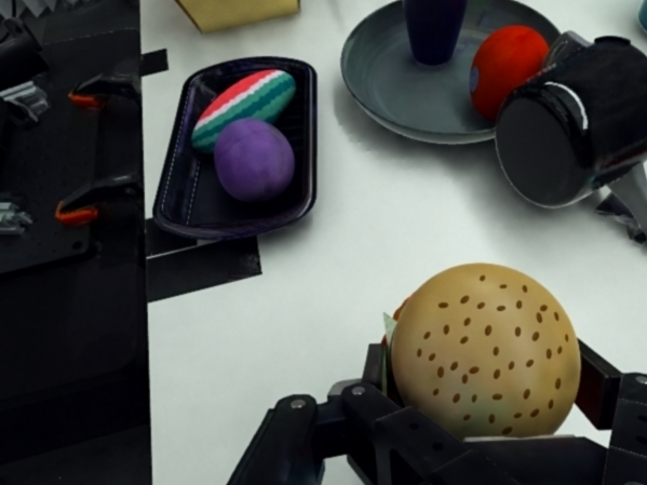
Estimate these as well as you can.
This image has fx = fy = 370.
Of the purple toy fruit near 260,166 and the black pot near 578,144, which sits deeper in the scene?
Farther: the purple toy fruit

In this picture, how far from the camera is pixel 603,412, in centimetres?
Close to 10.2 cm.

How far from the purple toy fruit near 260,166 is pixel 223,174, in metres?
~0.039 m

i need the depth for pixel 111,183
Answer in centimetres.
The camera is 46.3 cm from pixel 111,183.

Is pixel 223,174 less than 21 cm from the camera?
no

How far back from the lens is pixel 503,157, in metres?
About 0.343 m from the camera.

